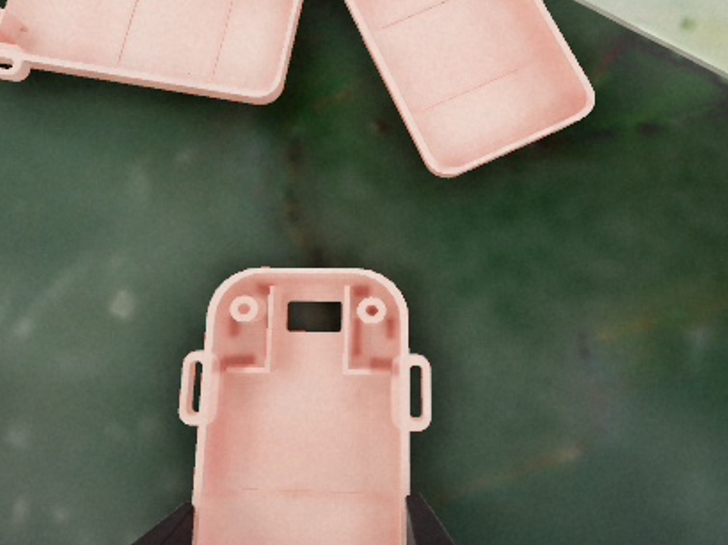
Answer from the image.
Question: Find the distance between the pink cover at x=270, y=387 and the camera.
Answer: 9.7 cm

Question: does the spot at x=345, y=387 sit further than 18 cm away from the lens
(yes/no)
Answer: no

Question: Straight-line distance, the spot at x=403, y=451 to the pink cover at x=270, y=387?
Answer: 3.2 cm

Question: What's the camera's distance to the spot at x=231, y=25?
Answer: 10.6 cm

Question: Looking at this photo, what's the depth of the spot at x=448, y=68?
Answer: 10.4 cm

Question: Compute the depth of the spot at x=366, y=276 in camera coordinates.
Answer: 9.0 cm

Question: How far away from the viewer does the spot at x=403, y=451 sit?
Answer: 8.6 cm

